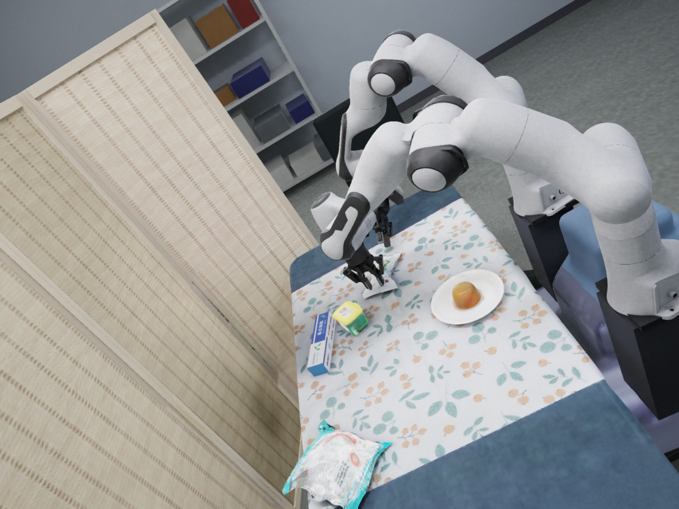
Depth check: is pixel column 548, row 203 in front of pixel column 211, row 252 from the camera's point of view? Return JSON.
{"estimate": true}

Is the camera more than 6ft away from pixel column 42, row 199? Return JSON.
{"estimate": false}

distance from camera to the amber jelly located at column 463, row 298 in feet? Return JSON.
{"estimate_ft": 4.4}

I'd like the distance from the camera to the white round plate located at column 447, row 312. (in feet) Return JSON.
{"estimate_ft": 4.5}

Check if pixel column 600, row 129 is closer to camera than pixel column 302, row 451. Return JSON.
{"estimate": true}

Of pixel column 320, row 471 and pixel column 72, row 175, which sits deeper in the scene? Return JSON.
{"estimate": "pixel column 72, row 175"}

